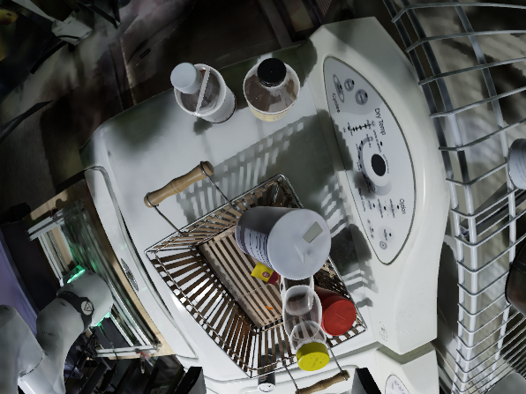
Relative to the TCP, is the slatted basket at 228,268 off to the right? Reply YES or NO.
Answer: NO
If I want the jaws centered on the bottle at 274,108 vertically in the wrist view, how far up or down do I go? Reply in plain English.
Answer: According to the wrist camera, the bottle at 274,108 sits relative to the claw's center line at 0.207 metres up.
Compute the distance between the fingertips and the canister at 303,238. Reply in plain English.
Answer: The canister at 303,238 sits 0.173 metres from the gripper's fingertips.
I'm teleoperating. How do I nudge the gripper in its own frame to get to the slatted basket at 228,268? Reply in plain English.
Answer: The fingertips will meet the slatted basket at 228,268 after a gripper-frame move of 0.101 metres left, 0.033 metres down and 0.335 metres forward.
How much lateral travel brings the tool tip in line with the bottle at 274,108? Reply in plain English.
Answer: The sideways correction needed to align the end effector with the bottle at 274,108 is 0.008 metres left.
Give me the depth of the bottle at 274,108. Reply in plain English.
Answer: The range from the camera to the bottle at 274,108 is 0.290 metres.
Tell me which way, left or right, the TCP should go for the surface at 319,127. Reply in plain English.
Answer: Aligning the TCP with the surface at 319,127 requires a shift to the right.
